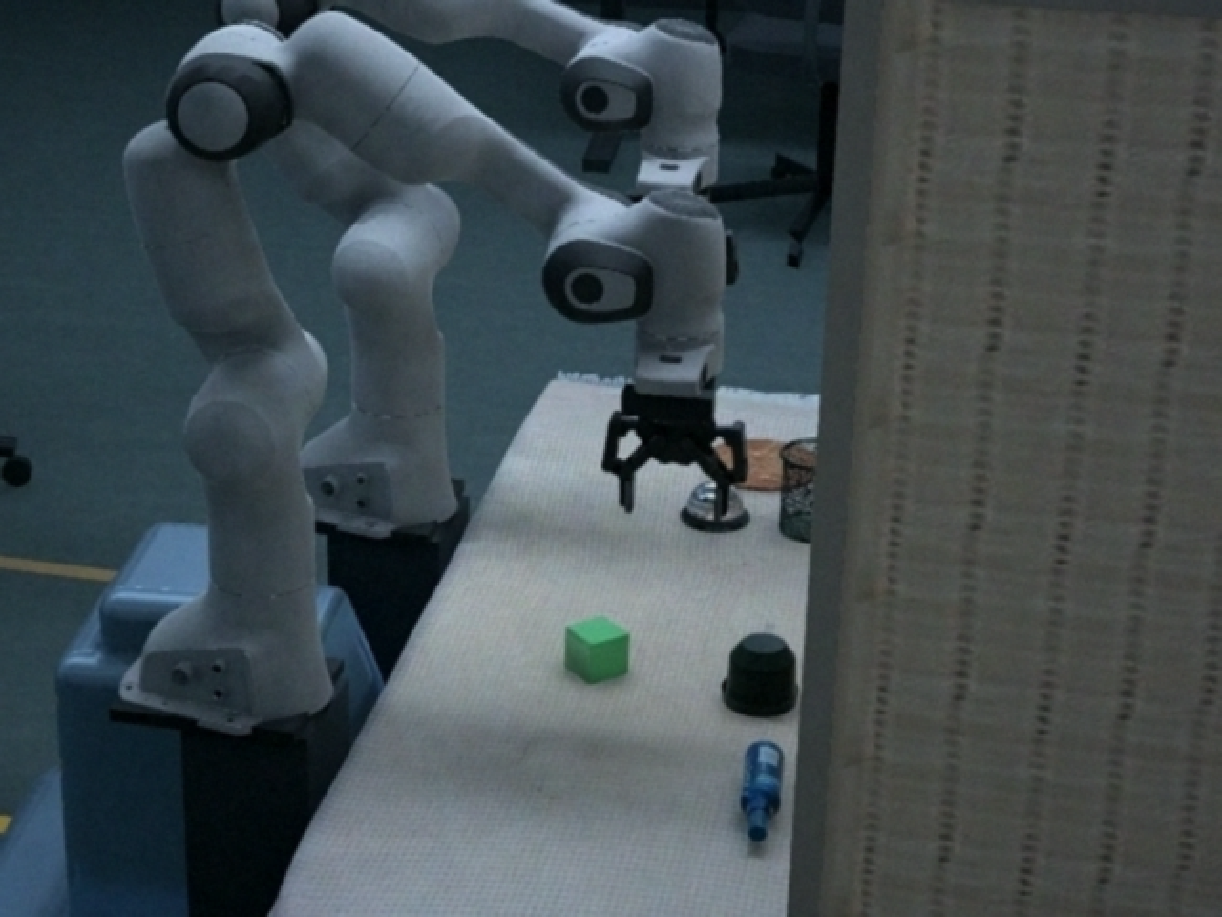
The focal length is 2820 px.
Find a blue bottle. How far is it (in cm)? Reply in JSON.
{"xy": [768, 776], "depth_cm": 279.7}
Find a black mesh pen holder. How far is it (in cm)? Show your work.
Location: (797, 522)
Opposite edges: (798, 439), (798, 542)
Size in the image = 542 - 439 = 103 px
Physical size ≈ 12.7 cm
Depth = focal length * physical size / size in the image = 2820 * 12.7 / 103 = 347.7 cm
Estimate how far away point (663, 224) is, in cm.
273.2
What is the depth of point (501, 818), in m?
2.789
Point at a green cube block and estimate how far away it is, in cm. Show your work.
Location: (594, 663)
Opposite edges: (595, 683), (598, 617)
Size in the image = sqrt((598 - 595)^2 + (683 - 617)^2) = 66 px
Physical size ≈ 7.6 cm
Depth = focal length * physical size / size in the image = 2820 * 7.6 / 66 = 324.7 cm
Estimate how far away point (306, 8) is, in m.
3.149
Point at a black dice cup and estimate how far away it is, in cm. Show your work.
Location: (762, 654)
Opposite edges: (760, 632), (760, 704)
Size in the image = 704 - 632 = 72 px
Physical size ≈ 7.9 cm
Depth = focal length * physical size / size in the image = 2820 * 7.9 / 72 = 309.4 cm
